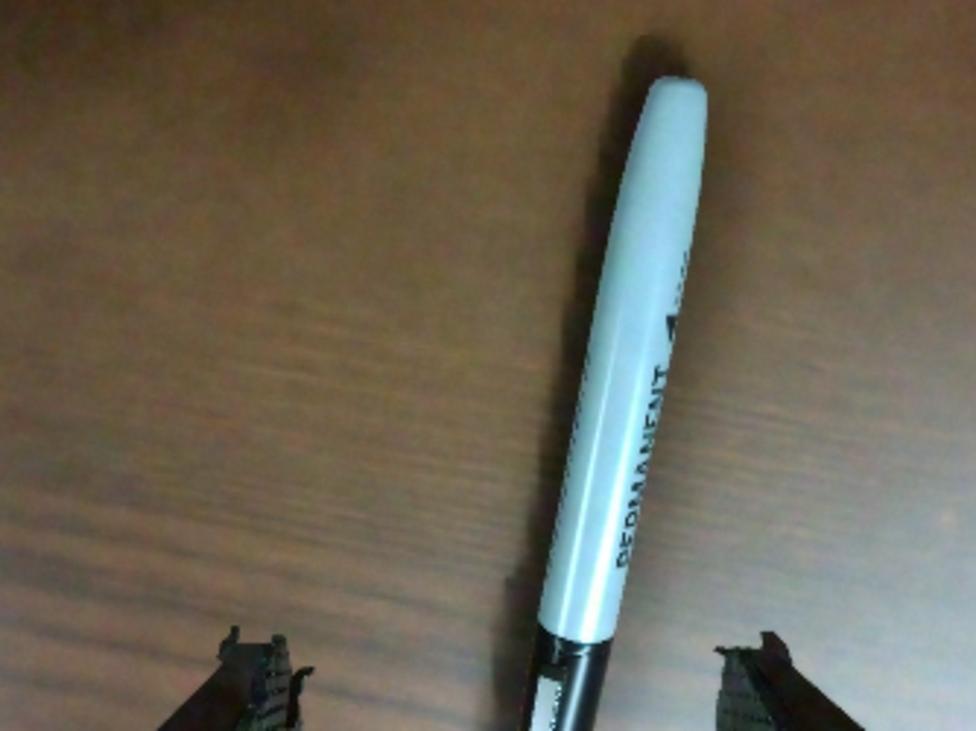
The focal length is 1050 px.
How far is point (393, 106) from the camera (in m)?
0.161
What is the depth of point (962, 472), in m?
0.169
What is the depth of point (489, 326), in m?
0.168
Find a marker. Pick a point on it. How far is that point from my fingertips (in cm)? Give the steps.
Where the fingertips would meet: pixel (510, 703), depth ≈ 9.5 cm
Marker: pixel (656, 194), depth ≈ 15.0 cm
Ahead = object depth - fingertip depth = 15.0 - 9.5 = 5.5 cm
Right of the fingertips ≈ 2.4 cm
Down from the fingertips ≈ -5.7 cm
Distance = √(ahead² + right² + down²) = √(5.5² + 2.4² + (-5.7)²) = 8.3 cm
